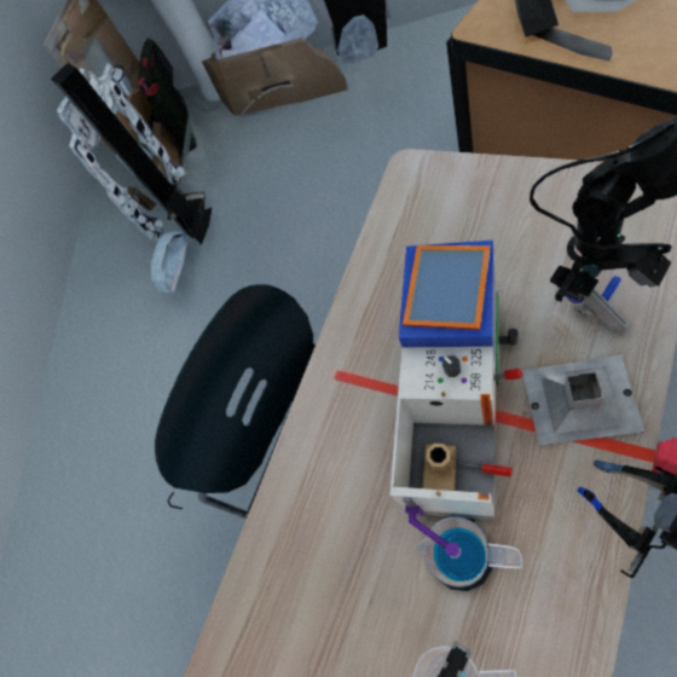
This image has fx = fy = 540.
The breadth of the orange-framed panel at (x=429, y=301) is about 11.1cm.
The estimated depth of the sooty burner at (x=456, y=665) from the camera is 69.5cm.
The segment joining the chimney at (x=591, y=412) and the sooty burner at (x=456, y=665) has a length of 43.2cm.
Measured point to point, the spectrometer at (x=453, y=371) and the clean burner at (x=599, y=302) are 30.5cm apart.
